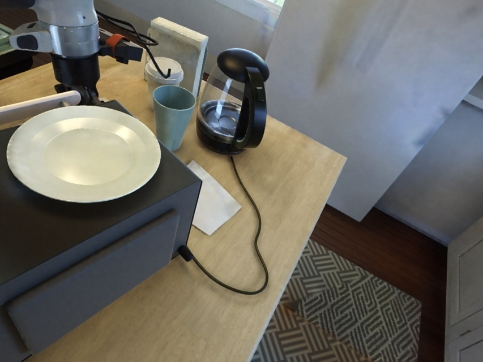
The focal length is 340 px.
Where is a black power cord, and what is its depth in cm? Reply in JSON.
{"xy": [265, 268], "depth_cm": 62.6}
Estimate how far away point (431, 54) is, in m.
1.362
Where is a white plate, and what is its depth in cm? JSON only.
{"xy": [94, 146], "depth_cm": 44.3}
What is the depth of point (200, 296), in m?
0.565
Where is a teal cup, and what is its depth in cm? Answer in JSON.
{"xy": [174, 99], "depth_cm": 76.1}
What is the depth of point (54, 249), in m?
0.341
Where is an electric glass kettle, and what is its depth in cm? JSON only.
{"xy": [235, 75], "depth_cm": 69.2}
